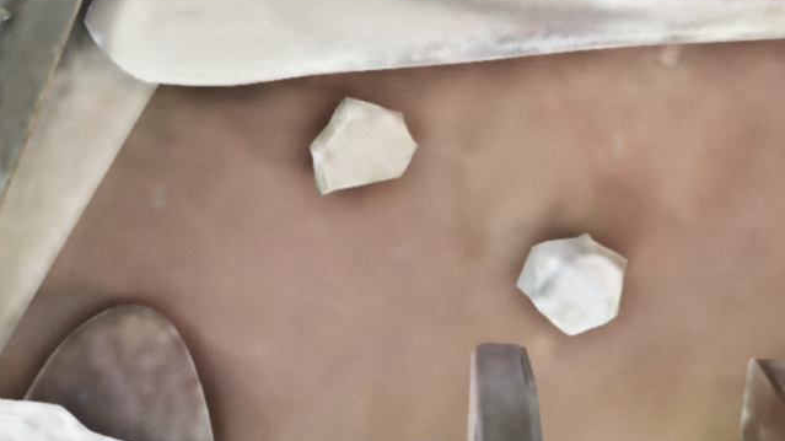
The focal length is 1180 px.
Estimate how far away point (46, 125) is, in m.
0.210
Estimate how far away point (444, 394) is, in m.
0.220
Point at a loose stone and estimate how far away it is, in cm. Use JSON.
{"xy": [553, 280], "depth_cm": 20.6}
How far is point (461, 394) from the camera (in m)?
0.219
